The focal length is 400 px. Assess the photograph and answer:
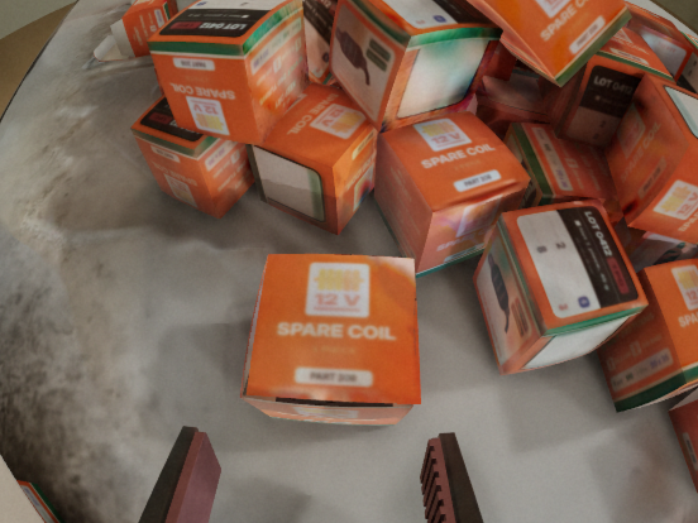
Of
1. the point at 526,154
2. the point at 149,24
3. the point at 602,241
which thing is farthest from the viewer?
the point at 149,24

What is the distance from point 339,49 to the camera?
6.10 inches

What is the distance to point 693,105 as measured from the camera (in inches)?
4.31

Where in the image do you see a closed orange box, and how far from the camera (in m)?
(691, 342), 0.107 m

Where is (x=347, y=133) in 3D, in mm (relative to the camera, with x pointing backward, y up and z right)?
(-160, 54, -1)

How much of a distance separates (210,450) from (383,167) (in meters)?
0.13

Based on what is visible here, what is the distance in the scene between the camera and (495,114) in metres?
0.17

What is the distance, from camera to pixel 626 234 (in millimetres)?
154

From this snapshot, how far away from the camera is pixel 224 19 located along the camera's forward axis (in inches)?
5.04

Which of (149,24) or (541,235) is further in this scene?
(149,24)

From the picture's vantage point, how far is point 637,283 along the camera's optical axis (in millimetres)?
122

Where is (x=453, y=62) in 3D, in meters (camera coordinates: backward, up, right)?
(-0.138, 0.078, 0.041)

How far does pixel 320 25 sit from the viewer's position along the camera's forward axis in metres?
0.17

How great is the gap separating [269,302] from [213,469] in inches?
2.11

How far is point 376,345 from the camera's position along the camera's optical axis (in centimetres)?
11.1

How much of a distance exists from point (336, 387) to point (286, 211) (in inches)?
4.57

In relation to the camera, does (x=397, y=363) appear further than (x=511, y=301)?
No

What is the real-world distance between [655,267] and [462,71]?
112 millimetres
